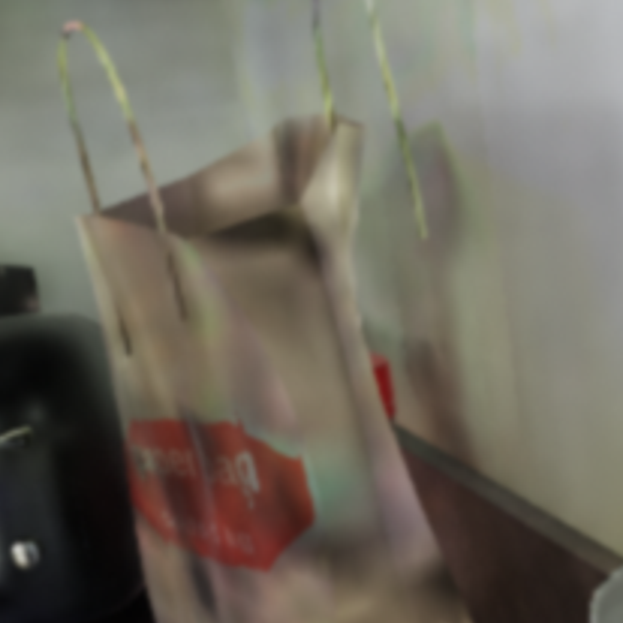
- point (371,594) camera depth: 24.6 inches
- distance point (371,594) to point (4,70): 30.8 inches
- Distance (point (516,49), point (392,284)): 11.3 inches
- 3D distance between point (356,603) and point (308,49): 23.3 inches
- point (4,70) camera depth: 51.0 inches
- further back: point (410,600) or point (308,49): Point (308,49)
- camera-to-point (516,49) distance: 31.0 inches
